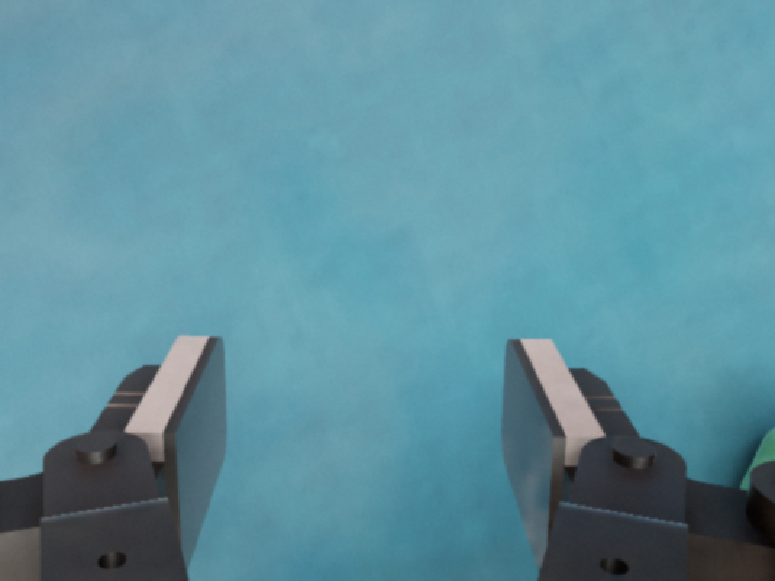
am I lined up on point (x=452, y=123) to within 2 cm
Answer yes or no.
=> No
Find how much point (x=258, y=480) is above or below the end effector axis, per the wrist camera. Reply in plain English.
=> Measured in the wrist cam image, point (x=258, y=480)'s vertical distance from the end effector's aim line is 4.1 cm down.
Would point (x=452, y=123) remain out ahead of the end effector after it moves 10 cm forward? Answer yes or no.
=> No
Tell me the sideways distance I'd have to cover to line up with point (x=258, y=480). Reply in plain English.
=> Measured sideways from the fingers, the position of point (x=258, y=480) is 2.3 cm to the left.
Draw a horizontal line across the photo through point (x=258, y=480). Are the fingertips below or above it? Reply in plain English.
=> In the photo, the fingertips are above point (x=258, y=480).
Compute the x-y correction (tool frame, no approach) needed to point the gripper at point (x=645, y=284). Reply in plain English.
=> To aim the arm at point (x=645, y=284), jog it 6.3 cm to the right and 0.0 cm up.
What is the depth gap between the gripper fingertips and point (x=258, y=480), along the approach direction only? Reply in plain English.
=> For the fingertips to be even with point (x=258, y=480), the arm must advance 4.6 cm.
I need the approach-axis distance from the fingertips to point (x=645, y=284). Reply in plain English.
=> The fingertips would draw level with point (x=645, y=284) after a forward move of 6.1 cm.
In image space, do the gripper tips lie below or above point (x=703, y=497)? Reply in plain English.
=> In the image, the gripper tips are above point (x=703, y=497).
